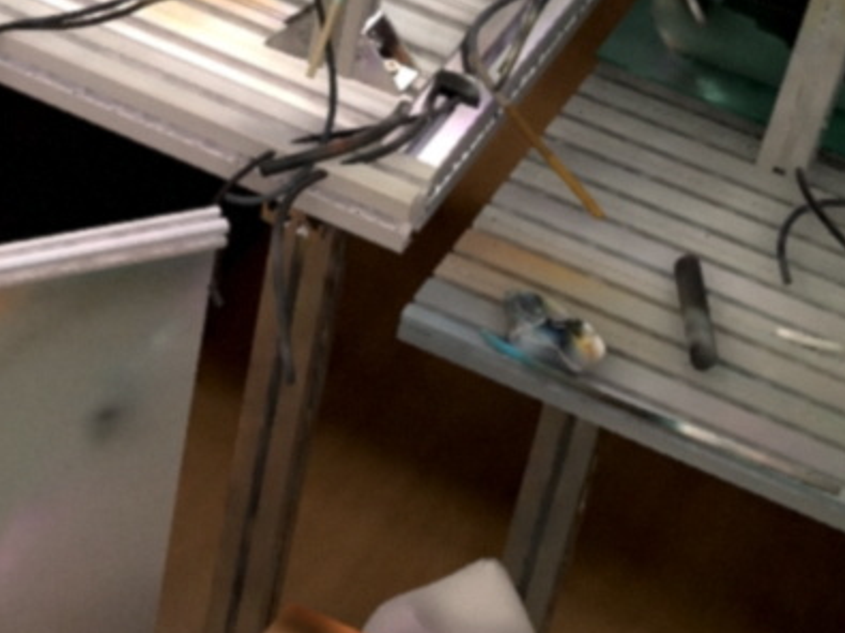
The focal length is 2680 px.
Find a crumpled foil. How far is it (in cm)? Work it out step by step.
Pixel: (550, 347)
Opposite edges: (503, 309), (601, 358)
Apparent size = √((601 − 503)² + (358 − 309)²) = 110 px
Physical size ≈ 6.2 cm
Depth = focal length × physical size ÷ apparent size = 2680 × 6.2 ÷ 110 = 151.1 cm
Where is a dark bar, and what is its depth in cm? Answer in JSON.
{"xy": [692, 276], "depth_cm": 154.7}
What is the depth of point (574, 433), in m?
1.784
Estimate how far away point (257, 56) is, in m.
1.629
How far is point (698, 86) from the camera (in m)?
1.711
